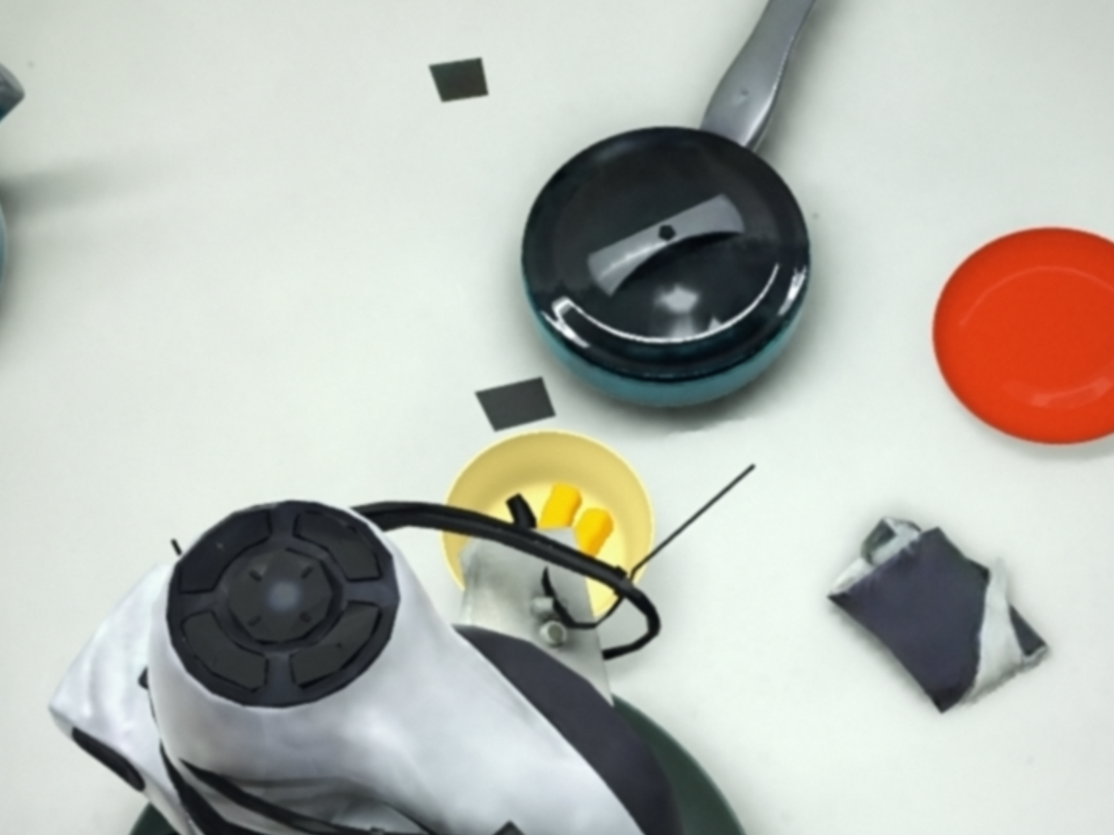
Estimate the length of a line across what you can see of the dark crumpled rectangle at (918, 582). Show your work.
Physical size ≈ 7.6 cm
Edges: (870, 533), (1007, 672)
Size in the image = √((1007 - 870)² + (672 - 533)²) = 195 px
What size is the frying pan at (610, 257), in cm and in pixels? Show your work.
Physical size ≈ 11.3 cm
Edges: (521, 251), (810, 251)
Size in the image = 810 - 521 = 289 px
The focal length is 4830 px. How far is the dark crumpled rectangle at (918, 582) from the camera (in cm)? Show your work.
Distance from the camera = focal length · physical size / size in the image = 4830 · 7.6 / 195 = 188.2 cm
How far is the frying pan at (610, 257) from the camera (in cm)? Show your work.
Distance from the camera = focal length · physical size / size in the image = 4830 · 11.3 / 289 = 188.9 cm
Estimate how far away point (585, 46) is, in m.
1.969
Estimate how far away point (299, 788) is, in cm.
143.2
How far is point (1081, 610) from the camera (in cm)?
186.8
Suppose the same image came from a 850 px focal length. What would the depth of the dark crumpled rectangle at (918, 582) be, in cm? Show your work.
Distance from the camera = focal length · physical size / size in the image = 850 · 7.6 / 195 = 33.1 cm
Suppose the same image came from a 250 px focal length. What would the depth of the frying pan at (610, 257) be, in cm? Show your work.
Distance from the camera = focal length · physical size / size in the image = 250 · 11.3 / 289 = 9.8 cm
